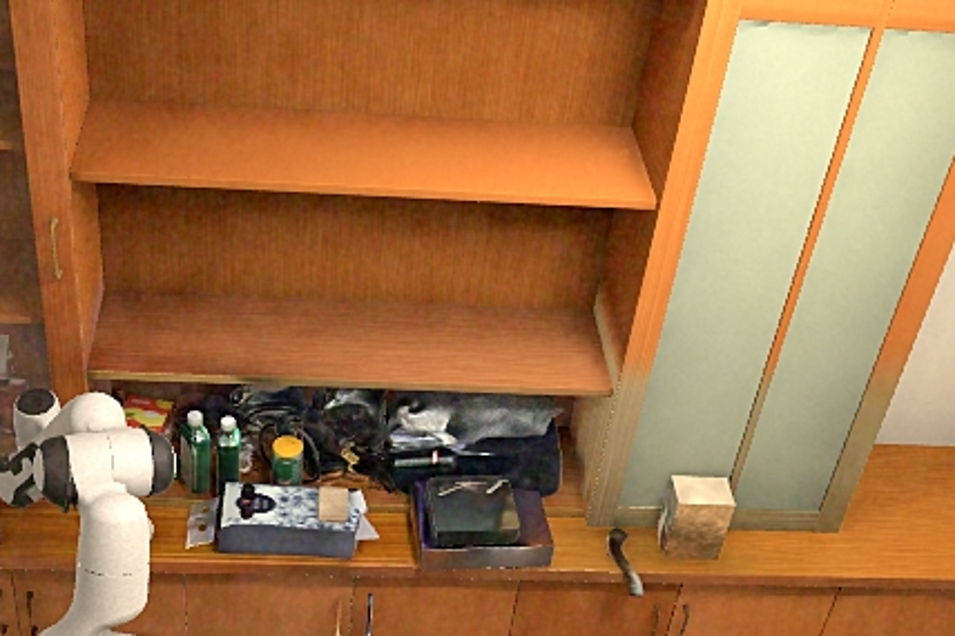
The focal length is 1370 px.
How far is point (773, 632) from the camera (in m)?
3.161
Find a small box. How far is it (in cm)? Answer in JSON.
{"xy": [679, 534], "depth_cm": 294.0}
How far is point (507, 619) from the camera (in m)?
3.083
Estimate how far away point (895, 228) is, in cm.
257.9
